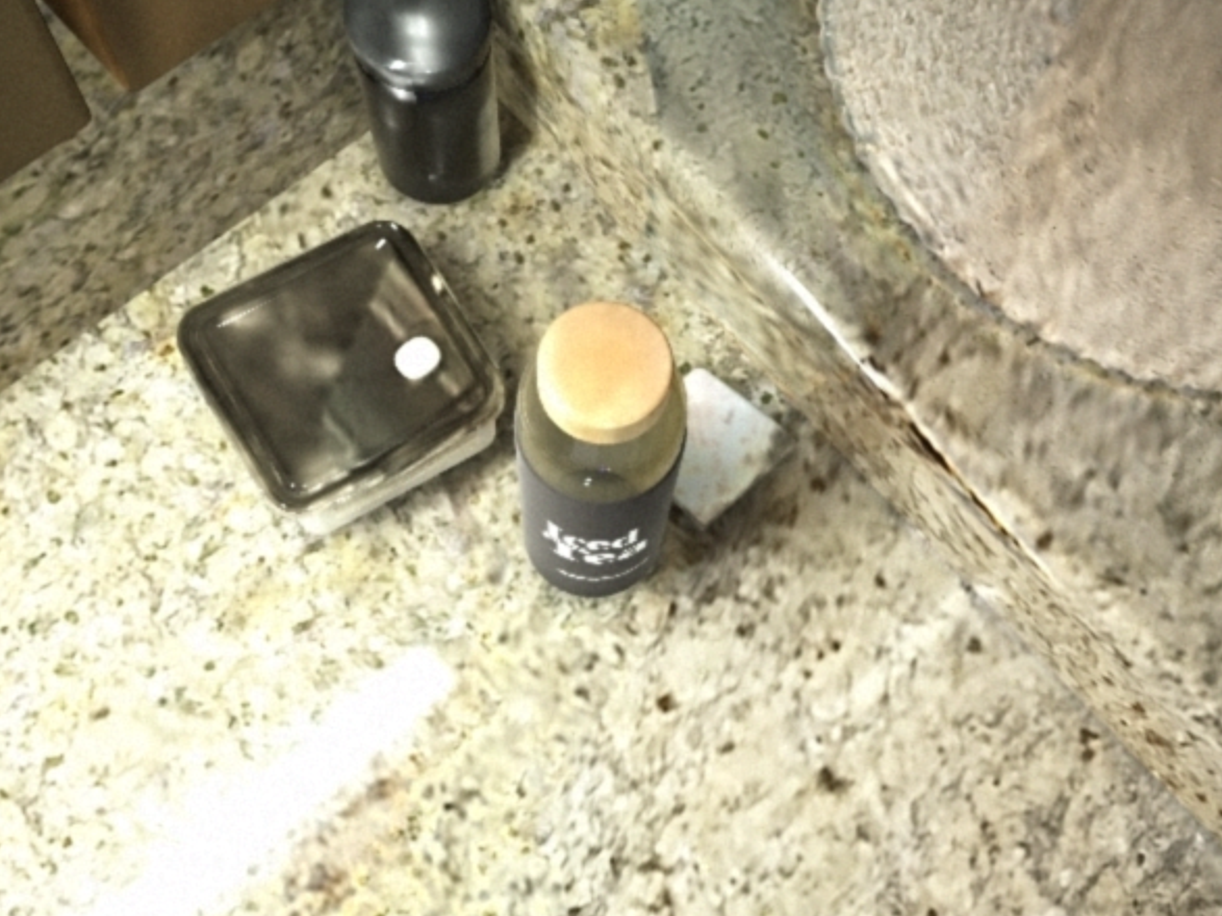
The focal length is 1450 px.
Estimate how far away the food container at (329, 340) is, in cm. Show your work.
Real span ≈ 12.4 cm
Opposite edges: (227, 437), (462, 310)
Span in pixels = √((462 - 227)² + (437 - 310)²) = 267 px
Distance from the camera = focal length × real span / span in pixels = 1450 × 12.4 / 267 = 67.3 cm
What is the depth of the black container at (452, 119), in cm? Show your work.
Real span ≈ 6.4 cm
Opposite edges: (360, 84), (495, 74)
Span in pixels = √((495 - 360)² + (84 - 74)²) = 135 px
Distance from the camera = focal length × real span / span in pixels = 1450 × 6.4 / 135 = 68.7 cm
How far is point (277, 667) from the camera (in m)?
0.708
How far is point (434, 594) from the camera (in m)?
0.728
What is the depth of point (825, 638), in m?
0.750
